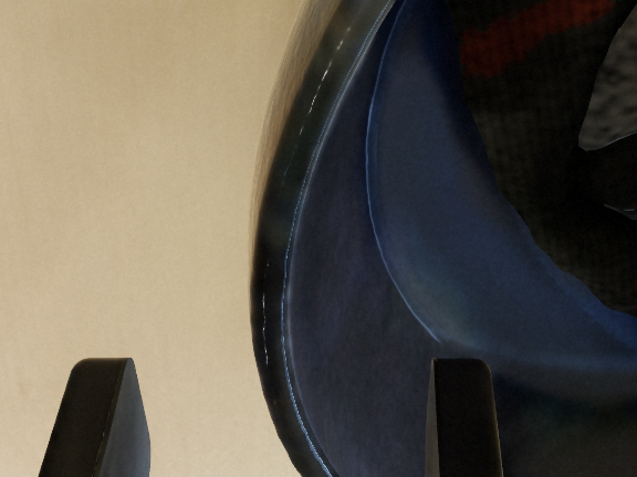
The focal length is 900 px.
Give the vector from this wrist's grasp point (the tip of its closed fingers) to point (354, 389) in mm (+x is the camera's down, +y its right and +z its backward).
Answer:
(4, 11, -37)

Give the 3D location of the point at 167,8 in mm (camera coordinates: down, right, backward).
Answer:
(-39, -25, -152)

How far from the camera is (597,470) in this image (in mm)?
189

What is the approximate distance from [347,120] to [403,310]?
0.047 m

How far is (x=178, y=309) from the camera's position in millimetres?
197

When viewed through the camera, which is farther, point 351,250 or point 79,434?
point 351,250

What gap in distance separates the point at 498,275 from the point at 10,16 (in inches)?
3.97

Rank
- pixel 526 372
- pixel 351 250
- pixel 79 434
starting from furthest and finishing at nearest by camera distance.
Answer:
pixel 526 372
pixel 351 250
pixel 79 434

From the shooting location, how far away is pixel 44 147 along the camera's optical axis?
166mm

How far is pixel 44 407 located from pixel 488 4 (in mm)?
141

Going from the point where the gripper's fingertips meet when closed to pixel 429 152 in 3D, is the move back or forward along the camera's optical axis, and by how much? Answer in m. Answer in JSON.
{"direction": "forward", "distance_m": 0.040}

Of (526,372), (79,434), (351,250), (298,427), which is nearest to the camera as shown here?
(79,434)

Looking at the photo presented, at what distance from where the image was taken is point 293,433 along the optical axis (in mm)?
125

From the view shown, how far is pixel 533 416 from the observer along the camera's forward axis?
7.39 inches

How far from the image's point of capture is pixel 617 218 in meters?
0.163

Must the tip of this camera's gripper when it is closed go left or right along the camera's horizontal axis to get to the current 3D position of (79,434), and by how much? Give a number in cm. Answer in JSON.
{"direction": "left", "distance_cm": 2.1}

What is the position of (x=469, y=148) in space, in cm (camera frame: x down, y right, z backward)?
(-1.6, 2.7, -15.9)

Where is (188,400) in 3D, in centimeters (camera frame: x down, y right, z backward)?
(3.9, -3.1, -21.7)

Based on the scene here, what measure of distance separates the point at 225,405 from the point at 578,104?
0.119 m

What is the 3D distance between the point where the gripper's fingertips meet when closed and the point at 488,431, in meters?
0.029

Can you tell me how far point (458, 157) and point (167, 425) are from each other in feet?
0.349

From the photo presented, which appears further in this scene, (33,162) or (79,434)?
(33,162)

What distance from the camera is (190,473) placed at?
23.5 centimetres

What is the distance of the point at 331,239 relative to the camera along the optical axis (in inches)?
5.62

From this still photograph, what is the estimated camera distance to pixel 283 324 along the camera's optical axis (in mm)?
111

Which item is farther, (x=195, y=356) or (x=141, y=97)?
(x=195, y=356)
